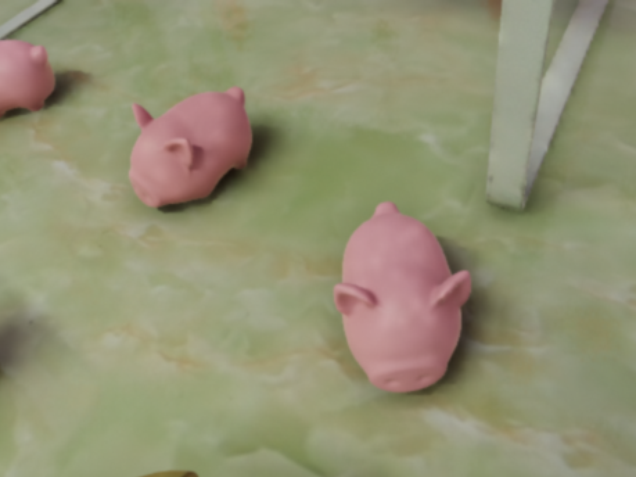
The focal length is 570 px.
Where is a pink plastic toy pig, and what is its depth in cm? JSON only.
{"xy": [420, 336], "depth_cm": 13.4}
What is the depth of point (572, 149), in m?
0.20
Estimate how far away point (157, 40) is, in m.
0.28
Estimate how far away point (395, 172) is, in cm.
20.2
